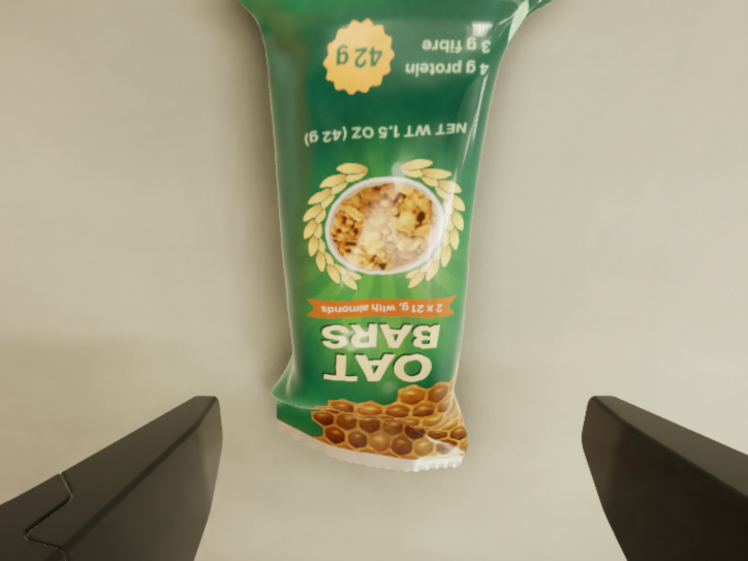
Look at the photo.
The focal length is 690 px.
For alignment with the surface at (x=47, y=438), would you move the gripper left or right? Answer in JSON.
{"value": "left"}
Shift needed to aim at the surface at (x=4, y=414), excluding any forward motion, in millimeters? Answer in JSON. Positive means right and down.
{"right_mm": -119, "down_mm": 61}
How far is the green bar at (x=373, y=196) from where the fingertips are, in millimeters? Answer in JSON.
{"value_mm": 40}
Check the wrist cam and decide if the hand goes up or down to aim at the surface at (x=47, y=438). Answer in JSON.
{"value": "down"}
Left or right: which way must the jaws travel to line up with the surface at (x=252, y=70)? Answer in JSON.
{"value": "left"}
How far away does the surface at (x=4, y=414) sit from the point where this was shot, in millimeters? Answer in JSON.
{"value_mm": 219}
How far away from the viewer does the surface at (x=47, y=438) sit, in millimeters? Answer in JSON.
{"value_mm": 226}
